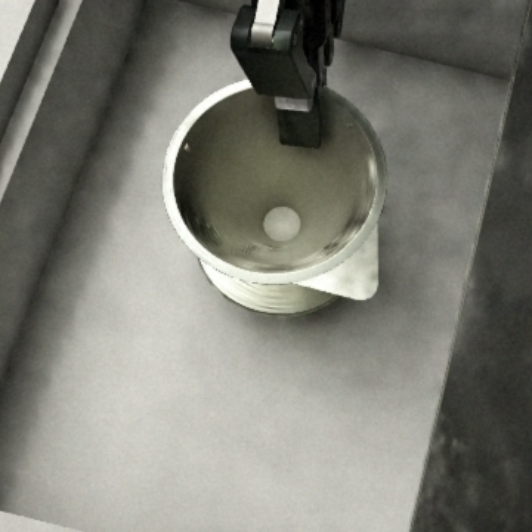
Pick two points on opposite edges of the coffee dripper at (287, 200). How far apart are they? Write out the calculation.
Physical size ≈ 10.7 cm
Opposite edges: (162, 191), (382, 207)
Apparent size = √((382 - 162)² + (207 - 191)²) = 221 px
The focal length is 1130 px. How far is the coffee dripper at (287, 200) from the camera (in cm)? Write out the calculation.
Depth = focal length · physical size / apparent size = 1130 · 10.7 / 221 = 54.7 cm
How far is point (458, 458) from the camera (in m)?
0.471
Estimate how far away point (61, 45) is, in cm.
60.7
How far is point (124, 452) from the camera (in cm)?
62.9
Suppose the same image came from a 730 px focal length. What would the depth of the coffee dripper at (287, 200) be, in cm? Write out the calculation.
Depth = focal length · physical size / apparent size = 730 · 10.7 / 221 = 35.3 cm
